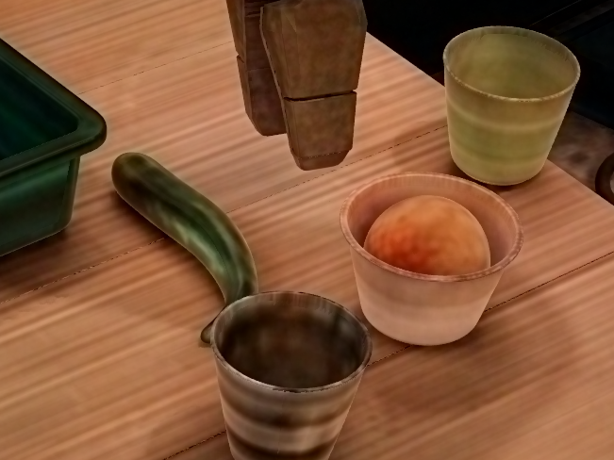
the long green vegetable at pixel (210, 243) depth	1.53 metres
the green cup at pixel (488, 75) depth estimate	1.65 metres
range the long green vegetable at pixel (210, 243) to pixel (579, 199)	0.23 metres
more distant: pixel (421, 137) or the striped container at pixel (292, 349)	pixel (421, 137)
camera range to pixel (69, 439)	1.42 metres
